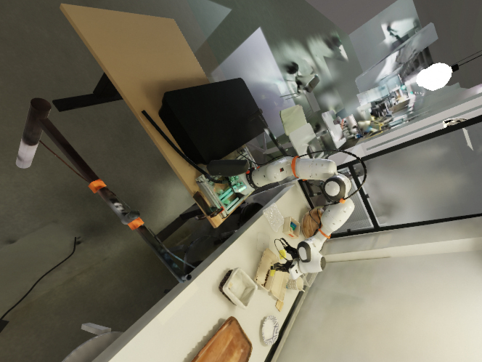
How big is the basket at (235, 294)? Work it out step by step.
True size ≈ 19.7 cm
Edge pixels: (225, 274), (251, 300)
Size in the image = sqrt((251 - 225)^2 + (300 - 274)^2) = 37 px
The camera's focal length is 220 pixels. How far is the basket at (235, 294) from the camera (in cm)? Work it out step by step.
Depth = focal length * true size / size in the image = 220 * 19.7 / 37 = 117.1 cm
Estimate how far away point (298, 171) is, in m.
1.15
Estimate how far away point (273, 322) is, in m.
1.38
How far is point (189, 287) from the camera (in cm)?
105.8
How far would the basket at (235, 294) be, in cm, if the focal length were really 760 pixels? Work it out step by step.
Depth = focal length * true size / size in the image = 760 * 19.7 / 37 = 404.6 cm
